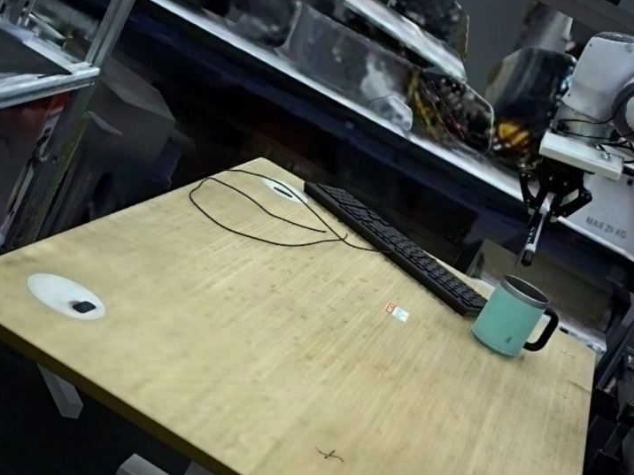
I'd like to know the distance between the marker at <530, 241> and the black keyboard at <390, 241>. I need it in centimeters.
29
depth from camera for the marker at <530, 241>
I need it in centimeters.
211
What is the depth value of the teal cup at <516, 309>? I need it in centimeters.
203
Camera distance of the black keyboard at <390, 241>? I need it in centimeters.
229
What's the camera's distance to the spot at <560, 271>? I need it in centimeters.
279
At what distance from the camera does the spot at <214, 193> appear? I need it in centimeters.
211
